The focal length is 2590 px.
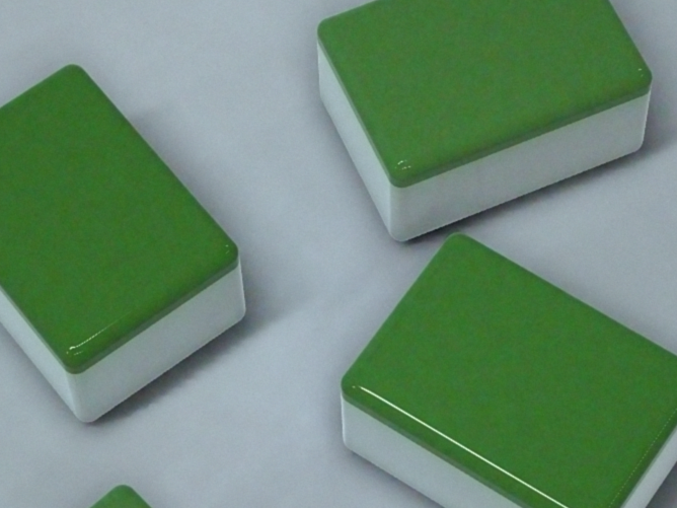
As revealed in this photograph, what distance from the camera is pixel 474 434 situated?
437mm

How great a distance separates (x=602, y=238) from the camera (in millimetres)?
485

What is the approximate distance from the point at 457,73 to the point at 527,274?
1.69 inches

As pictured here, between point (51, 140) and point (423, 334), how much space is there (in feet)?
0.254

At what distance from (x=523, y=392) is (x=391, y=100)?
2.47 inches

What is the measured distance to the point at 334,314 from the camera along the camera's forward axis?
1.570ft

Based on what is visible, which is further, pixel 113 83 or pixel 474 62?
pixel 113 83

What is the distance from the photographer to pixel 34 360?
470 mm

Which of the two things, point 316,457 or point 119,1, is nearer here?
point 316,457

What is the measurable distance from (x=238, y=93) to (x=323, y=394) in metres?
0.067

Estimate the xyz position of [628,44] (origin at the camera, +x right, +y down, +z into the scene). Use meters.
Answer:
(0.053, -0.038, 0.474)

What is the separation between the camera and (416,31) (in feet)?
1.563

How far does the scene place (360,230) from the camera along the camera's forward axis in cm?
48.7

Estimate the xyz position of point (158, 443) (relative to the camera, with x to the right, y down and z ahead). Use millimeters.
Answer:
(-32, 34, 467)

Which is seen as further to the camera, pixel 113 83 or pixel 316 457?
pixel 113 83

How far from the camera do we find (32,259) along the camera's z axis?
455mm

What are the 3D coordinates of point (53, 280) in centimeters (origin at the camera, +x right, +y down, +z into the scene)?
(-5.0, 0.5, 45.3)

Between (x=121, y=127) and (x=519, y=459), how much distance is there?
96 mm

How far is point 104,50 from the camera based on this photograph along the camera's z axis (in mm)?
508

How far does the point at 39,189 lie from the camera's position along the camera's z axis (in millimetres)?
462

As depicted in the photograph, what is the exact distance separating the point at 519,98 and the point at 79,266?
0.085 metres
